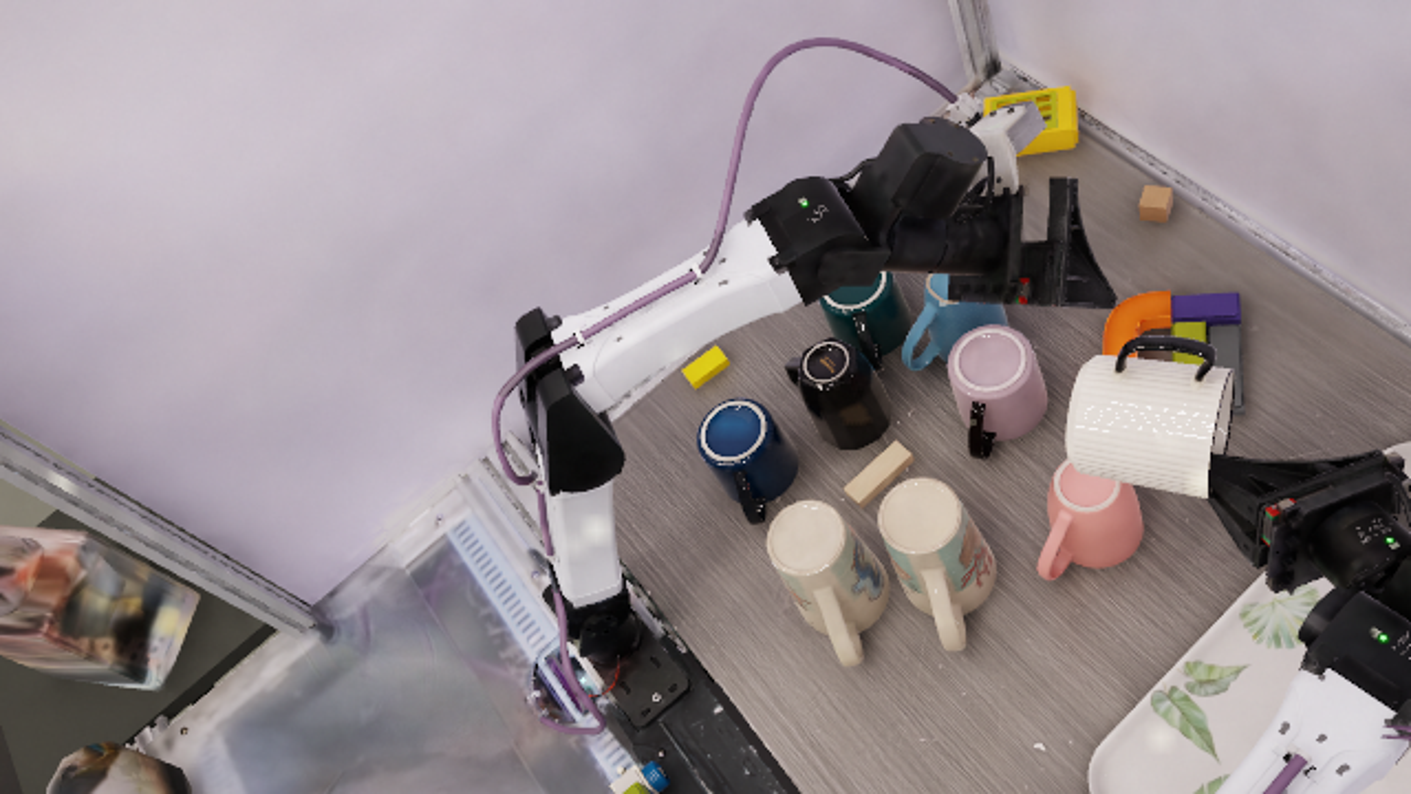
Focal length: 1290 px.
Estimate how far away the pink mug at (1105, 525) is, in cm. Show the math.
Actual size: about 8.7 cm
Edge pixels: (1049, 518), (1141, 531)
Apparent size = sqrt((1141 - 1049)^2 + (531 - 518)^2) = 93 px
Distance from the camera = focal length * actual size / apparent size = 1290 * 8.7 / 93 = 120.7 cm
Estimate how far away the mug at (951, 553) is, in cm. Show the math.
Actual size: about 8.6 cm
Edge pixels: (902, 584), (980, 535)
Apparent size = sqrt((980 - 902)^2 + (584 - 535)^2) = 92 px
Distance from the camera = focal length * actual size / apparent size = 1290 * 8.6 / 92 = 120.6 cm
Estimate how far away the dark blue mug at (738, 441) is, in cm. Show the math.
Actual size: about 11.6 cm
Edge pixels: (714, 408), (780, 496)
Apparent size = sqrt((780 - 714)^2 + (496 - 408)^2) = 110 px
Distance from the camera = focal length * actual size / apparent size = 1290 * 11.6 / 110 = 136.0 cm
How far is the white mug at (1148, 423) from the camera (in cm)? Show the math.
Actual size: about 10.8 cm
Edge pixels: (1136, 485), (1166, 335)
Apparent size = sqrt((1166 - 1136)^2 + (485 - 335)^2) = 153 px
Distance from the camera = focal length * actual size / apparent size = 1290 * 10.8 / 153 = 91.1 cm
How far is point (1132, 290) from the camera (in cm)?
133.9
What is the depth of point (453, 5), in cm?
113.8
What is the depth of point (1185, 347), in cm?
84.4
